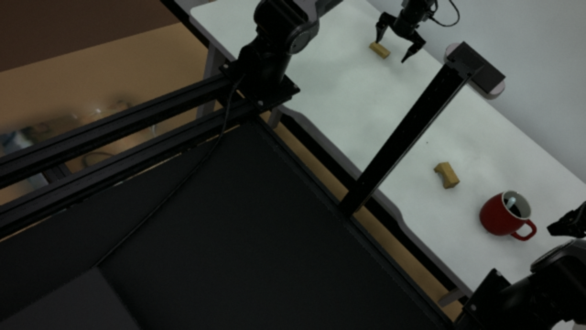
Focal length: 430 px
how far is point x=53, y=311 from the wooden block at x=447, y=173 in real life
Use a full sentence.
The straight-line distance between the wooden block at x=447, y=173 and point x=53, y=311 is 867 mm.
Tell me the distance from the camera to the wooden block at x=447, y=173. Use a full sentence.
The wooden block at x=447, y=173 lies at roughly 1050 mm from the camera.
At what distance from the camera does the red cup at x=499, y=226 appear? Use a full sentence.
The red cup at x=499, y=226 lies at roughly 978 mm from the camera.
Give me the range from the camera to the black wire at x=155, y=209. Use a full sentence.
Measured from the camera, the black wire at x=155, y=209 is 649 mm away.
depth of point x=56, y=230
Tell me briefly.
The depth of point x=56, y=230 is 597 mm.
